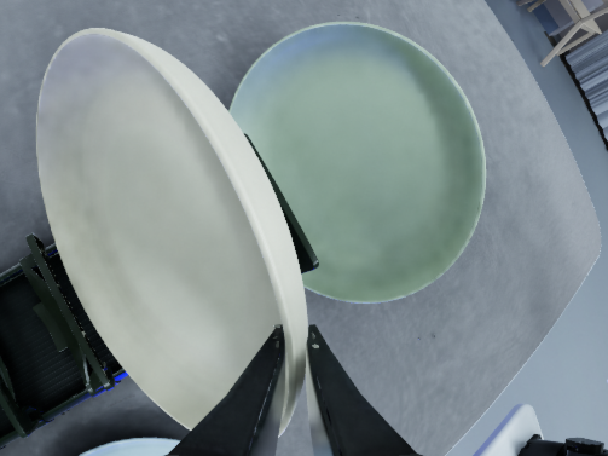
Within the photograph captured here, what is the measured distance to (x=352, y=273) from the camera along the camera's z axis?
0.290 m

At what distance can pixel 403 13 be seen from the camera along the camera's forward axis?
0.466 meters

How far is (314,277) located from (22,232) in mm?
236

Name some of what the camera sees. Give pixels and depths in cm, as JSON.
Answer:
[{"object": "cream plate", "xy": [155, 167], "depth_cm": 15.1}]

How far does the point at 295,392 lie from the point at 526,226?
1.566 feet

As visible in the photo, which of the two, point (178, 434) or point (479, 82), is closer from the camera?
point (178, 434)

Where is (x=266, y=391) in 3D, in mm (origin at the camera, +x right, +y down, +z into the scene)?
(-9, 38, 85)

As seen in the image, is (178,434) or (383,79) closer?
(383,79)

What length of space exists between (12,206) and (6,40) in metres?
0.173

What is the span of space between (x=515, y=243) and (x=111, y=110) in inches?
18.54

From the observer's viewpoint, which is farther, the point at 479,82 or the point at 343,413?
the point at 479,82

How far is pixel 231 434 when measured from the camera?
0.232 feet

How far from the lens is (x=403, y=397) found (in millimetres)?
340

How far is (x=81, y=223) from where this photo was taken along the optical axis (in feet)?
0.711

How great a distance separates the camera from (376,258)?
28.0 centimetres

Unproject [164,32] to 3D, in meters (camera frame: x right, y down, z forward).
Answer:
(-0.133, -0.192, 0.327)

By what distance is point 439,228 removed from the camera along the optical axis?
247 millimetres

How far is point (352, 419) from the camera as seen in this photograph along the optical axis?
0.077 m
